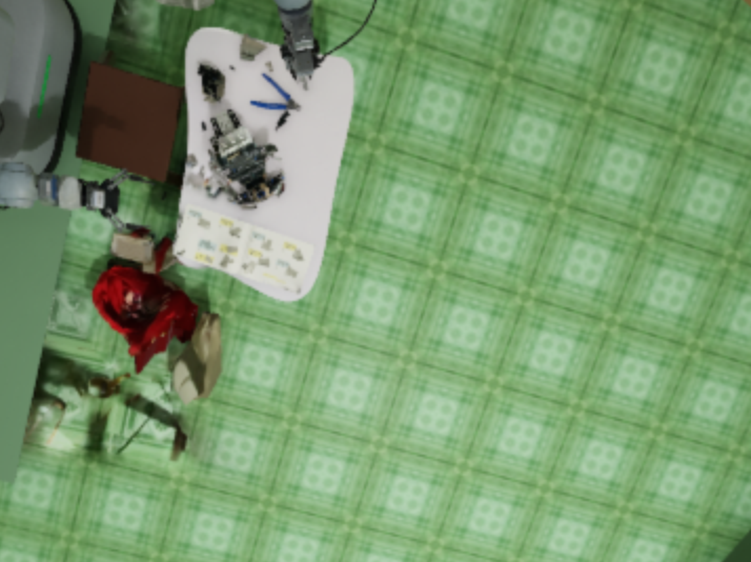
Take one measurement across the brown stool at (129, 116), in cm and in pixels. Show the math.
Actual size ≈ 26.2 cm
Edges: (82, 109), (178, 125)
Size in pixels = sqrt((178 - 82)^2 + (125 - 109)^2) = 97 px
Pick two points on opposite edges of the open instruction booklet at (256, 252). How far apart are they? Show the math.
Actual size ≈ 35.2 cm
Edges: (181, 229), (307, 269)
Size in pixels = sqrt((307 - 181)^2 + (269 - 229)^2) = 132 px
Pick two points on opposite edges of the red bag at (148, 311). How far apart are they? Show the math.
Actual size ≈ 26.8 cm
Edges: (121, 267), (168, 342)
Size in pixels = sqrt((168 - 121)^2 + (342 - 267)^2) = 89 px
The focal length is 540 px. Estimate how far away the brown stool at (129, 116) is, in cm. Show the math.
Depth = focal length * actual size / size in pixels = 540 * 26.2 / 97 = 145.9 cm
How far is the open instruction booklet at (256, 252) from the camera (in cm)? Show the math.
Depth = focal length * actual size / size in pixels = 540 * 35.2 / 132 = 144.0 cm
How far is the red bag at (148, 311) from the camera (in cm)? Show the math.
Depth = focal length * actual size / size in pixels = 540 * 26.8 / 89 = 162.6 cm
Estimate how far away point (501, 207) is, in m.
1.73
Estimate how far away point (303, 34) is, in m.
1.11
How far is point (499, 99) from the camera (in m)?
1.67
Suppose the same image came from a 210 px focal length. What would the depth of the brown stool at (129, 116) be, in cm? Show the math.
Depth = focal length * actual size / size in pixels = 210 * 26.2 / 97 = 56.7 cm
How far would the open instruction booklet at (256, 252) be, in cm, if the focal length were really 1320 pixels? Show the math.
Depth = focal length * actual size / size in pixels = 1320 * 35.2 / 132 = 352.0 cm
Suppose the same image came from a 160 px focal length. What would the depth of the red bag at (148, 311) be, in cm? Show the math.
Depth = focal length * actual size / size in pixels = 160 * 26.8 / 89 = 48.2 cm
